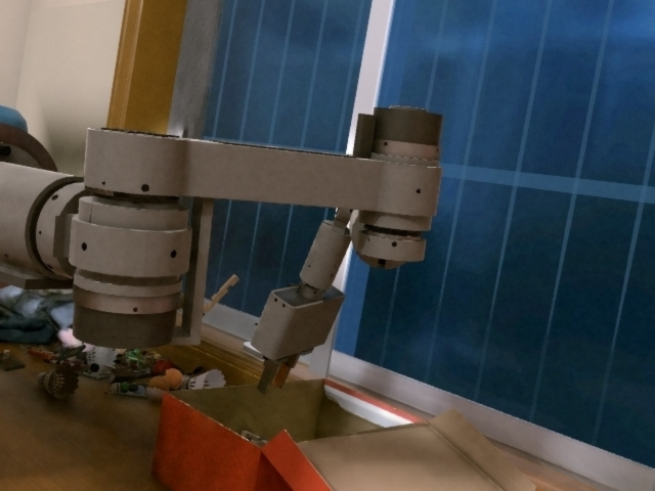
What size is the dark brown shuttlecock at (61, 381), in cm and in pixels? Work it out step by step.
True size ≈ 5.8 cm
Edges: (45, 388), (78, 376)
Size in the image = √((78 − 45)² + (388 − 376)²) = 35 px
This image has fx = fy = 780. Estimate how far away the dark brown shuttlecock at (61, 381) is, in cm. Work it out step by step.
Distance = focal length × true size ÷ size in the image = 780 × 5.8 ÷ 35 = 129.3 cm
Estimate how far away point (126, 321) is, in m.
0.616
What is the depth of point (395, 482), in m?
0.948
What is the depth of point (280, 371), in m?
1.141
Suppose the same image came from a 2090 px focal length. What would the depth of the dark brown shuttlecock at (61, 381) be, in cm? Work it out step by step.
Distance = focal length × true size ÷ size in the image = 2090 × 5.8 ÷ 35 = 346.3 cm
